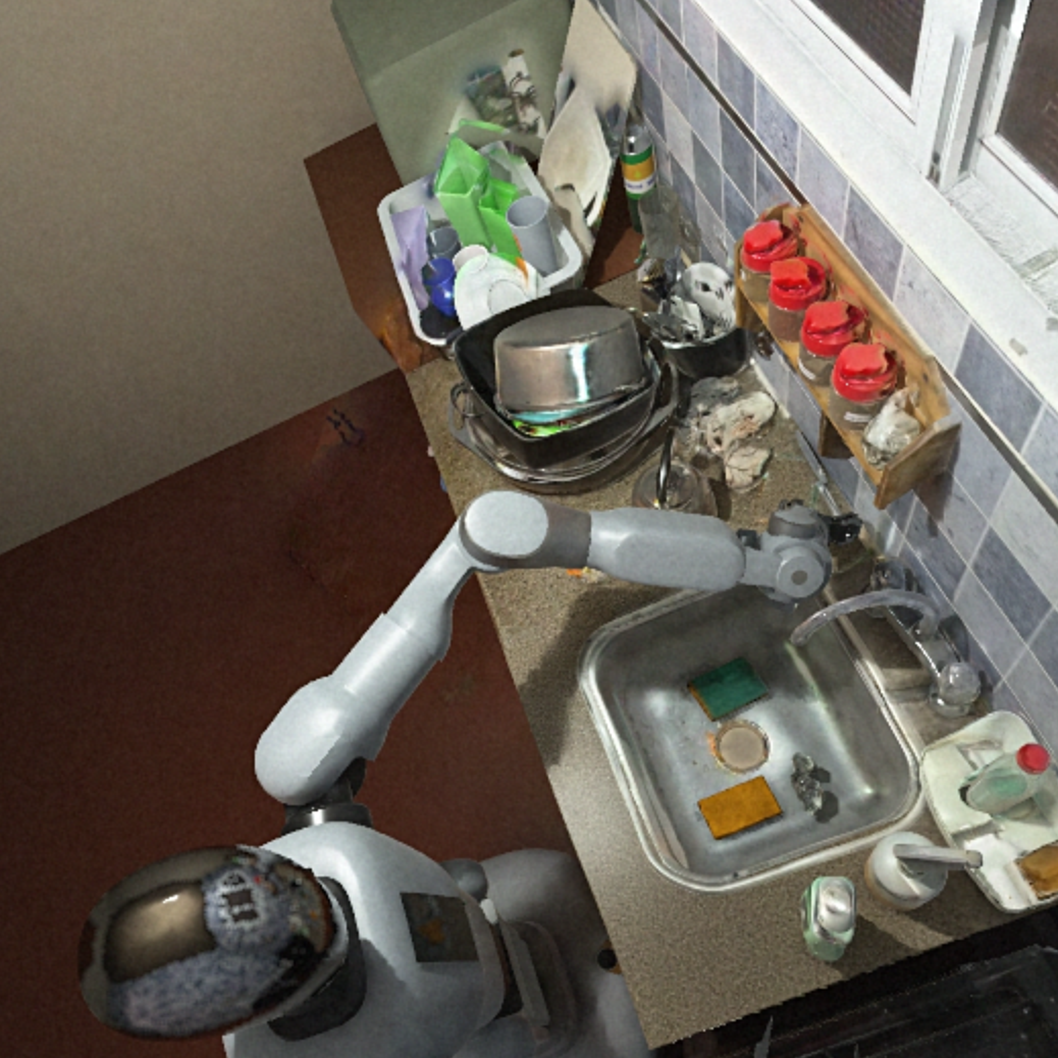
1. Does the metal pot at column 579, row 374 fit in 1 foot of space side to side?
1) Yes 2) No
1
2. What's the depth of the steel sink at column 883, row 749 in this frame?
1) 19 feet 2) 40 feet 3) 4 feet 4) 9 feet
3
